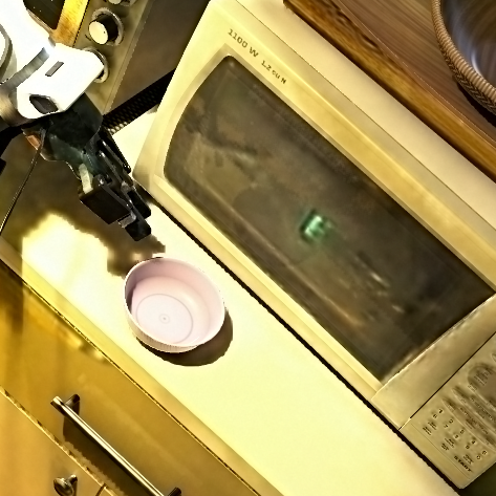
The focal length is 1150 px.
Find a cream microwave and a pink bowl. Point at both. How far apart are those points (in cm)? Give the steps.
Cream microwave: pixel (430, 236), depth ≈ 110.8 cm
Pink bowl: pixel (185, 315), depth ≈ 128.8 cm
Difference across the image ≈ 25.1 cm
Depth difference = 128.8 - 110.8 = 18.0 cm
Distance = sqrt(difference across the image^2 + depth difference^2) = sqrt(25.1^2 + 18.0^2) = 30.9 cm
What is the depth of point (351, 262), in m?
1.186
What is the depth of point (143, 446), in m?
1.324
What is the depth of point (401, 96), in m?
1.138
